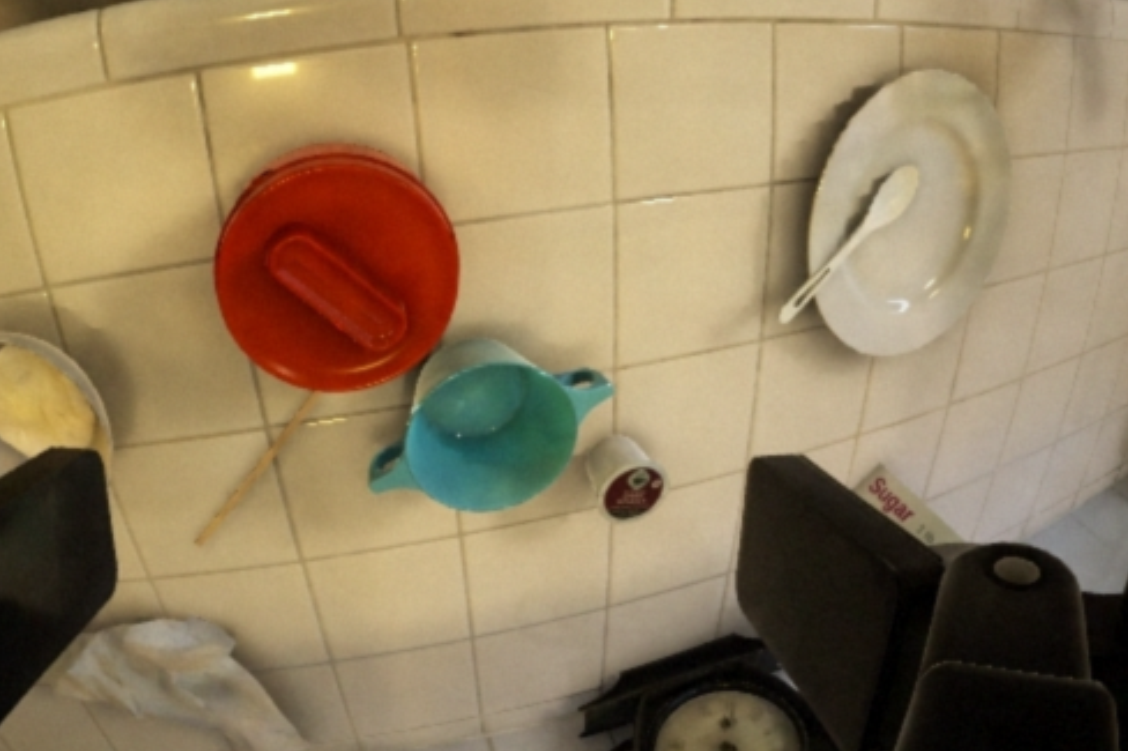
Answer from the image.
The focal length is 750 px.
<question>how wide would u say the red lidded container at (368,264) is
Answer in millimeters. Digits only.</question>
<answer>120</answer>
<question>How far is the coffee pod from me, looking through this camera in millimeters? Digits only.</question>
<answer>459</answer>
